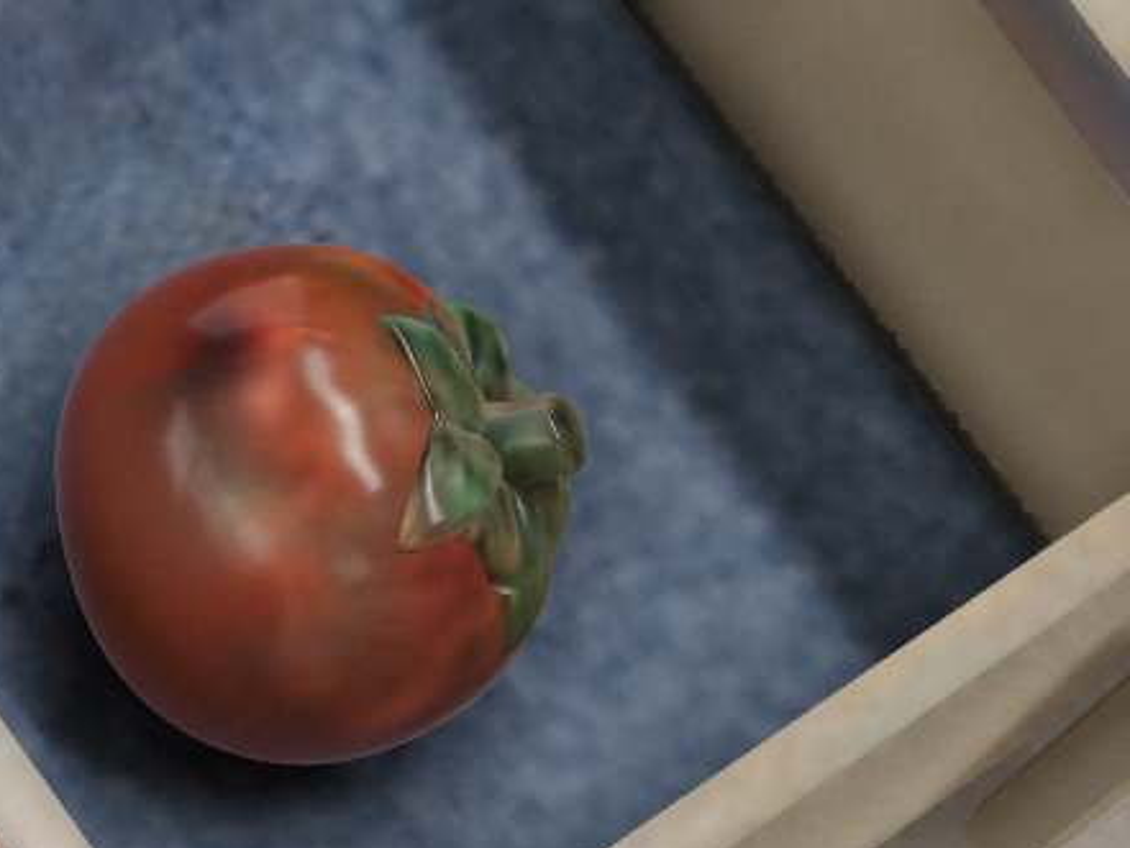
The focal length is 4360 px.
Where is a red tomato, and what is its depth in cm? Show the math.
Position in the image: (303, 439)
Edge pixels: (72, 384), (532, 627)
Size in pixels = √((532 - 72)² + (627 - 384)²) = 520 px
Real size ≈ 4.1 cm
Distance = focal length × real size / size in pixels = 4360 × 4.1 / 520 = 34.4 cm
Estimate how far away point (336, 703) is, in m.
0.34
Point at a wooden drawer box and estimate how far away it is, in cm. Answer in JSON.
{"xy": [1092, 744], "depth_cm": 38.5}
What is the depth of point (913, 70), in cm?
36.2
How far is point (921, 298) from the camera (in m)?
0.38
